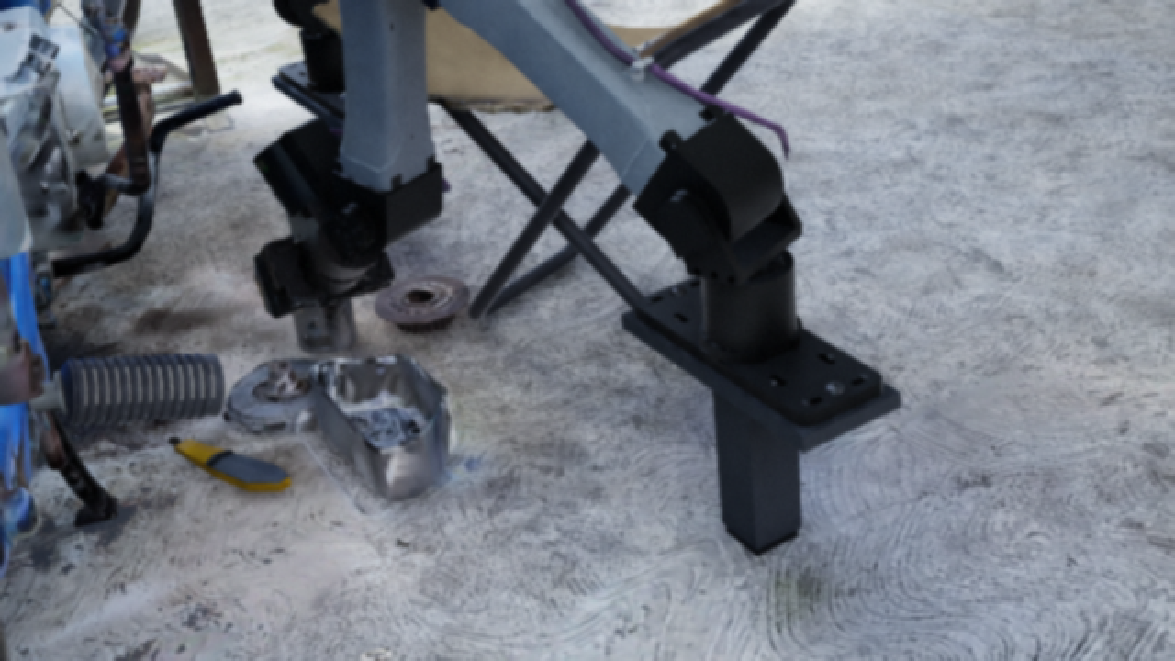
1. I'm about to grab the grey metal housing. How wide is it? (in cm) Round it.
10
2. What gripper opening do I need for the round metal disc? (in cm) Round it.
9
